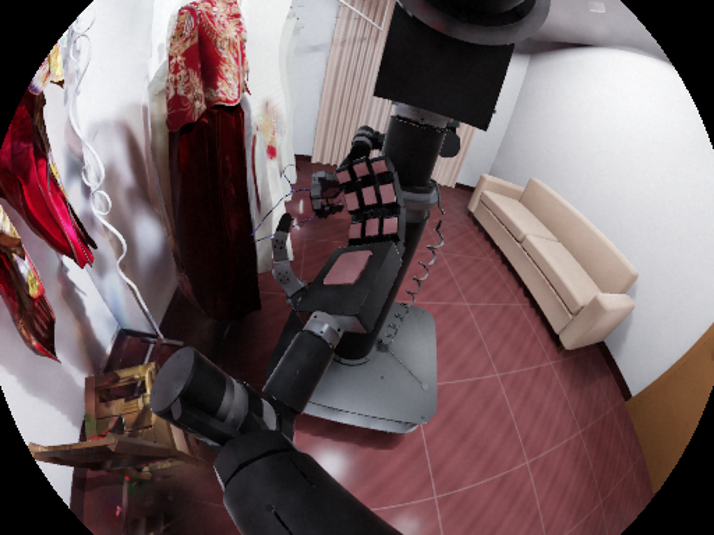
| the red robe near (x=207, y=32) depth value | 47.5 centimeters |
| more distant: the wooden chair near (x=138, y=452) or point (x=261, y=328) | point (x=261, y=328) |
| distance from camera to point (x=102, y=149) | 51.2 centimeters |
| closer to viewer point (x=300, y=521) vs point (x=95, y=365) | point (x=300, y=521) |
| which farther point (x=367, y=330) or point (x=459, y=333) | point (x=459, y=333) |
